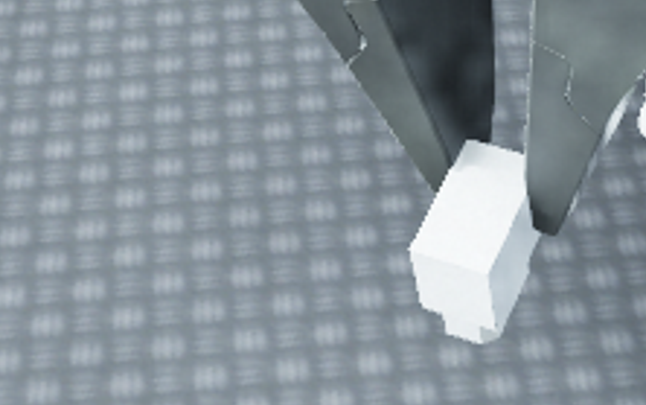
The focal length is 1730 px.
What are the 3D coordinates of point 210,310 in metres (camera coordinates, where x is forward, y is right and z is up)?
(0.362, -0.023, -0.022)

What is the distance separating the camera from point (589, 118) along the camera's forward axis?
0.741 ft

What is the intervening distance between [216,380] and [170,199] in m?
0.051

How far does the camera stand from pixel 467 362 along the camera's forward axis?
0.350 m

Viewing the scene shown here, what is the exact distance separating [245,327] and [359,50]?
0.428ft

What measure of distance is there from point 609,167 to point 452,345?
0.062m

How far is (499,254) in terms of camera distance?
24.8 cm

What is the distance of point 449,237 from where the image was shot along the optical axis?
0.250 metres

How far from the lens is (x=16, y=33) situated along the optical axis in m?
0.422

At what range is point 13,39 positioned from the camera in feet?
1.381

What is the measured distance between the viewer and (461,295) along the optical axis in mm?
254

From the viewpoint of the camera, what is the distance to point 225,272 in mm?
368

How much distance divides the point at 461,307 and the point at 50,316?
0.428ft

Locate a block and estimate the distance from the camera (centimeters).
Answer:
(487, 257), 24.7 centimeters

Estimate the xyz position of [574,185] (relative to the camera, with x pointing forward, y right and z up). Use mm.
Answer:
(244, 36, 2)
